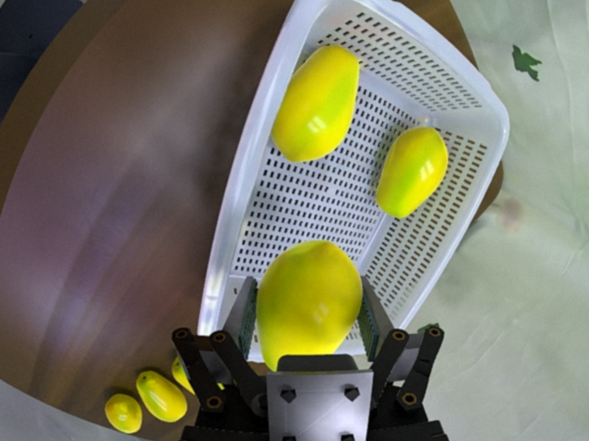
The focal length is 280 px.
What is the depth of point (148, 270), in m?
0.288
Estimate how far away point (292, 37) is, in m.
0.131
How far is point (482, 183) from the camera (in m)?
0.254
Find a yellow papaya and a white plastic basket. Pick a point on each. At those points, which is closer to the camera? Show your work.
Yellow papaya: at (316, 306), depth: about 14.6 cm
White plastic basket: at (475, 124), depth: about 25.0 cm
Comparison: 14.6 < 25.0
Closer to the camera: yellow papaya
